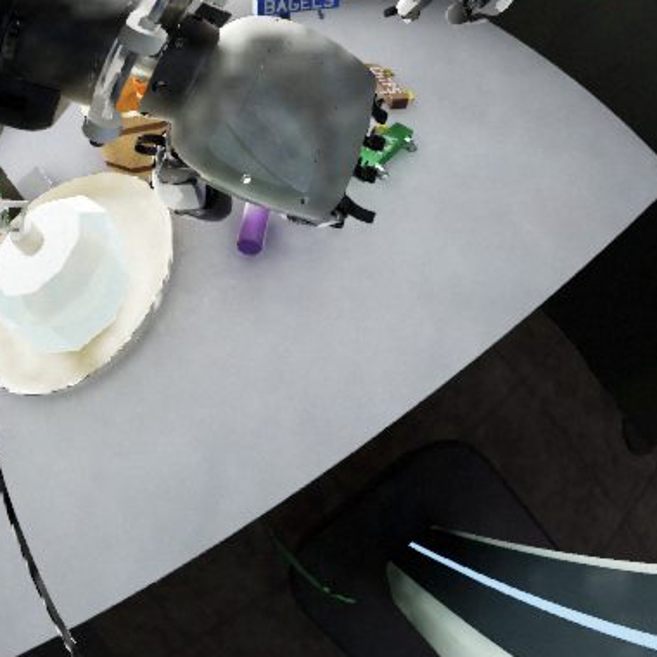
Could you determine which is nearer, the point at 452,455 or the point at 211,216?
the point at 211,216

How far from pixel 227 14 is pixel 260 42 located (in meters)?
0.119

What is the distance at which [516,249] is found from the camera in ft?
1.029

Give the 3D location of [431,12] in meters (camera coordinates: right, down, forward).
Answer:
(0.167, -0.569, 0.525)

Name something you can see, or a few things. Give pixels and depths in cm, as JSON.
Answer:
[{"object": "blue slat", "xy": [296, 2], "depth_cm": 28.2}, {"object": "purple-handled rod", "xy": [255, 236], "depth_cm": 27.0}, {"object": "white faceted dome", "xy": [78, 248], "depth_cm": 21.9}]

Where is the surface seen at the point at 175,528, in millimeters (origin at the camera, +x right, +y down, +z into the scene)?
(-100, 125, 215)

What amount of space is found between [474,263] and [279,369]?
178 mm

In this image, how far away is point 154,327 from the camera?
0.267 m

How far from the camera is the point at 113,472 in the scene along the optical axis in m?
0.225

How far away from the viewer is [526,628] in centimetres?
21.5

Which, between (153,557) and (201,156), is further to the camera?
(153,557)

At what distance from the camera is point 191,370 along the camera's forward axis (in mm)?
257

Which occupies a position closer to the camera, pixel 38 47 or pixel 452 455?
pixel 38 47

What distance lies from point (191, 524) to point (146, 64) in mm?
248

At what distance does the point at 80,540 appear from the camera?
204 mm

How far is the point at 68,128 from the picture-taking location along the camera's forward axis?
1.174 ft

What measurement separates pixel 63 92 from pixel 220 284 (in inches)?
7.25

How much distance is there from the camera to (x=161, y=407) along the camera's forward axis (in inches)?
9.67
